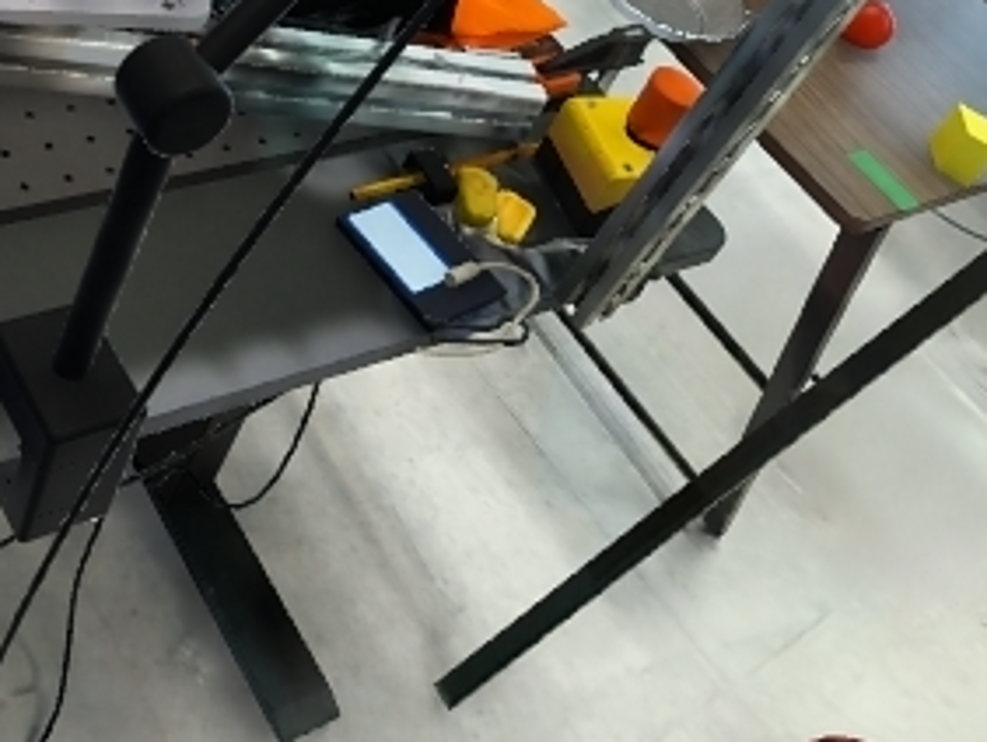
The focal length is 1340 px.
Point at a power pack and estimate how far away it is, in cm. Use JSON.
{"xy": [425, 250], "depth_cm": 78.0}
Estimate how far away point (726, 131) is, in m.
0.671
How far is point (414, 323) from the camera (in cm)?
75.0
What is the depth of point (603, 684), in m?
1.481
